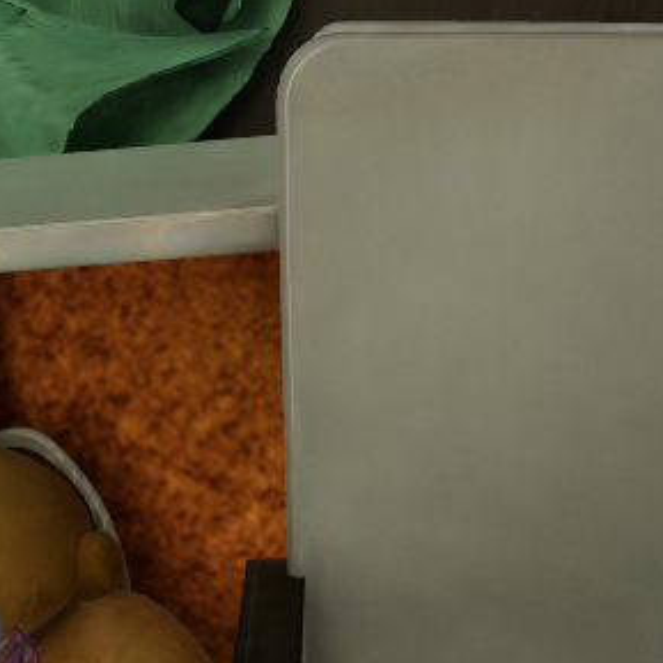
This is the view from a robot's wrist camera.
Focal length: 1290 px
How far away does the surface at (8, 184) sit from the point where this was shot?
1: 5.5 in 2: 8.0 in 3: 3.8 in 4: 2.6 in
Answer: 2: 8.0 in
What is the depth value of the surface at (175, 223)?
1: 6.1 in 2: 2.9 in
Answer: 1: 6.1 in
Estimate how far from the lens the surface at (294, 409) is.
1: 5.8 in 2: 12.6 in
Answer: 1: 5.8 in
Distance of the surface at (225, 65) from the lens?
1: 3.1 in 2: 11.9 in 3: 6.1 in
Answer: 2: 11.9 in
please estimate depth for the surface at (423, 193)
1: 5.5 in 2: 35.6 in 3: 19.2 in 4: 10.3 in
Answer: 1: 5.5 in
What's the distance between the surface at (225, 65) and the surface at (333, 278)?
1: 3.5 in 2: 1.8 in 3: 1.0 in 4: 6.7 in
Answer: 4: 6.7 in
What's the distance to the surface at (588, 654) from the camera position?
1: 3.2 in 2: 6.1 in 3: 11.7 in 4: 1.7 in
Answer: 2: 6.1 in
Guess how far the surface at (333, 278) is from the lens.
1: 5.6 in 2: 3.4 in
Answer: 1: 5.6 in
